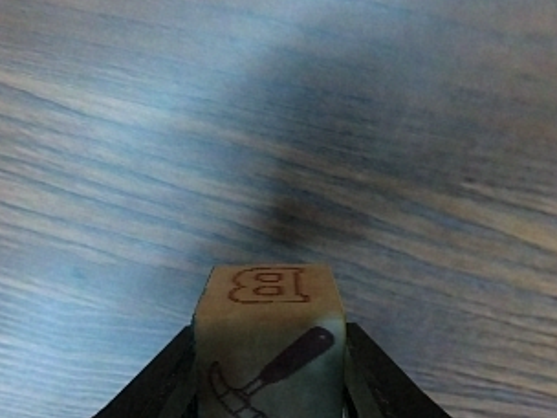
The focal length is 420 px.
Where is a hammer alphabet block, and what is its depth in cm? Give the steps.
Location: (240, 330)
Opposite edges: (194, 352), (344, 352)
Size in pixels = 344 - 194 = 150 px
Real size: about 2.9 cm
Distance from the camera = focal length * real size / size in pixels = 420 * 2.9 / 150 = 8.1 cm
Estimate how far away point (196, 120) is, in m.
0.130
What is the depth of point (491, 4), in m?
0.124
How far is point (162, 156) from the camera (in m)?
0.133
